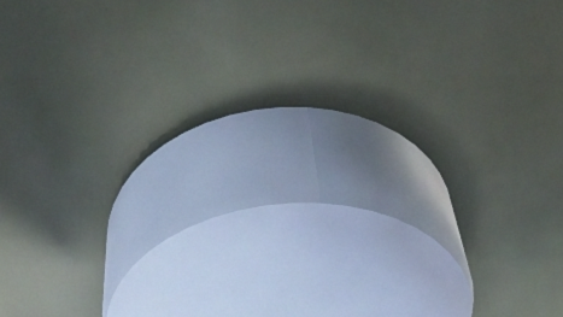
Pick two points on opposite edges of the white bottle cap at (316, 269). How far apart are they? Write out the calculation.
Physical span ≈ 3.1 cm
Edges: (105, 269), (468, 269)
Apparent span = 468 - 105 = 363 px
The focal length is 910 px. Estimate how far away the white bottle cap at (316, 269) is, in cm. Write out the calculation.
Distance = focal length · physical span / apparent span = 910 · 3.1 / 363 = 7.8 cm
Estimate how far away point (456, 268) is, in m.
0.077
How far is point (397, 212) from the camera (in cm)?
7.3
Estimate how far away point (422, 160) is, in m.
0.081
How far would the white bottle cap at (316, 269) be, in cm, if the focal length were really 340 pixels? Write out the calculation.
Distance = focal length · physical span / apparent span = 340 · 3.1 / 363 = 2.9 cm
